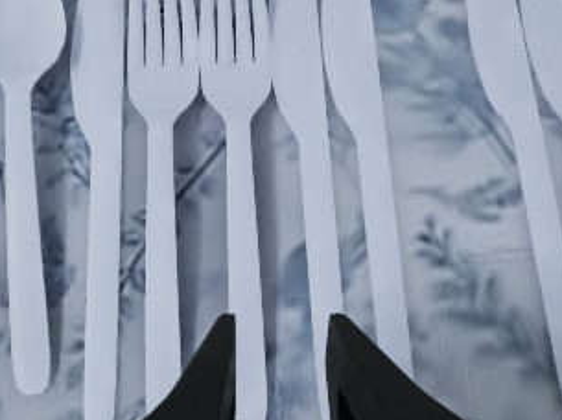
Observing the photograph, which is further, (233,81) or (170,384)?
(233,81)

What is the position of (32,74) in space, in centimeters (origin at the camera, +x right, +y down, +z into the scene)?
(-8.6, -4.7, 18.1)

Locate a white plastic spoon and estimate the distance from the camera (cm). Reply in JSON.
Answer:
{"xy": [24, 50], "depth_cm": 19.0}

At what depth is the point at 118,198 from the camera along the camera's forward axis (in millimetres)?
177

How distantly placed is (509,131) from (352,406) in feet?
0.456

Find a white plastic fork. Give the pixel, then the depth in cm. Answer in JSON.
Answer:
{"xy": [238, 102], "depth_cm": 18.5}

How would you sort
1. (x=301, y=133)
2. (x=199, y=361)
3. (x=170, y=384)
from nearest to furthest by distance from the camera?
1. (x=199, y=361)
2. (x=170, y=384)
3. (x=301, y=133)

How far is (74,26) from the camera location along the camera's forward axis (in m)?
0.194

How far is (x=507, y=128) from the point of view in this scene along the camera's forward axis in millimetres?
192

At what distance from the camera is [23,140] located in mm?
172

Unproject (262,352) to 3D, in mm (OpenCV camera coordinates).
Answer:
(-6, 44, 163)

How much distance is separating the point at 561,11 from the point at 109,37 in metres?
0.166

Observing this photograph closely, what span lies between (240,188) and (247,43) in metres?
0.058

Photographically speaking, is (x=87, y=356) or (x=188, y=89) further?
(x=188, y=89)

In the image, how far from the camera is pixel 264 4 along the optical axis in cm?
19.5

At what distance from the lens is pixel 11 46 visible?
0.190 metres

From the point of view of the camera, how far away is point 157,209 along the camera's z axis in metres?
0.169

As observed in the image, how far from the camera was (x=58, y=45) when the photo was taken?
0.612 ft

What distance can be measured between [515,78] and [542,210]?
1.93 inches
